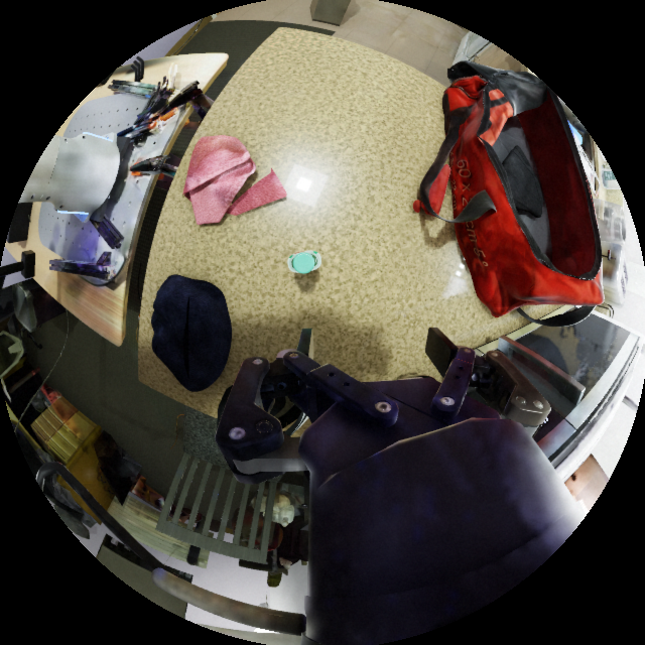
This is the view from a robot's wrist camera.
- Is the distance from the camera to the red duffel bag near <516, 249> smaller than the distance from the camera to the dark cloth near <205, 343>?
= Yep
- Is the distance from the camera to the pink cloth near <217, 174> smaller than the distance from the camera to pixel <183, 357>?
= Yep
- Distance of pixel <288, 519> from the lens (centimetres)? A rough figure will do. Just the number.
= 101
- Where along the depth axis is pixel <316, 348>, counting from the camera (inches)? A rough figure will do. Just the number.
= 15
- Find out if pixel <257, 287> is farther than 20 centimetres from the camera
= Yep
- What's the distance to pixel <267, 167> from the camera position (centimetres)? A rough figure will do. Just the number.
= 28
